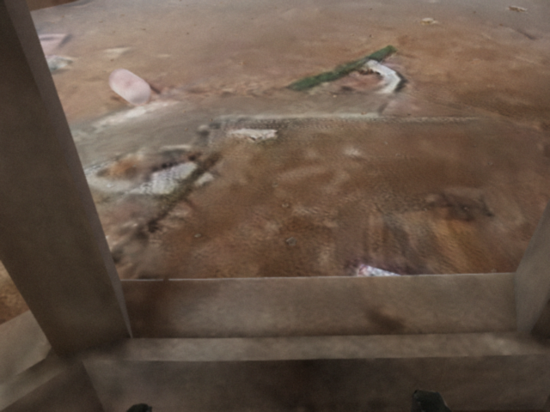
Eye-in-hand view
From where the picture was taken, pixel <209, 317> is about 182 mm away.
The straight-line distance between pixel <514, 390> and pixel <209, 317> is 115 mm.
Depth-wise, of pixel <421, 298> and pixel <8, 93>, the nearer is pixel <8, 93>.
